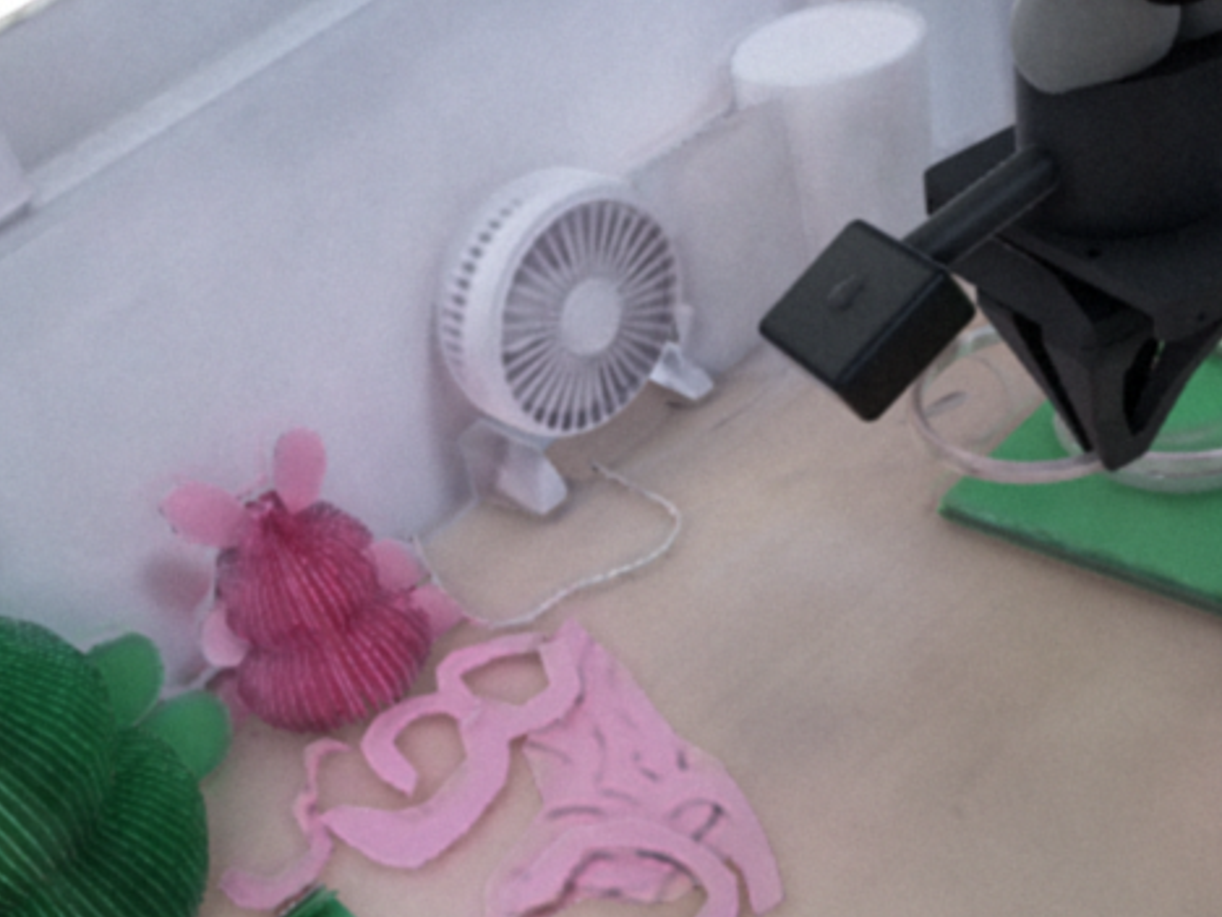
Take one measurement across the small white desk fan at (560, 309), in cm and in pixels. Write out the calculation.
Physical size ~ 11.4 cm
Opposite edges: (522, 175), (595, 428)
Size in pixels = sqrt((595 - 522)**2 + (428 - 175)**2) = 263 px
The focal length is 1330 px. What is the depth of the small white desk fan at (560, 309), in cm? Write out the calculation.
Distance = focal length * physical size / size in pixels = 1330 * 11.4 / 263 = 57.7 cm
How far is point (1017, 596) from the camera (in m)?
0.48
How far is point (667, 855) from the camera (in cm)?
44.5
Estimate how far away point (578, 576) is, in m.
0.56
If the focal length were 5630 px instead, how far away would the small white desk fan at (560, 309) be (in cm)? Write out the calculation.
Distance = focal length * physical size / size in pixels = 5630 * 11.4 / 263 = 244.0 cm
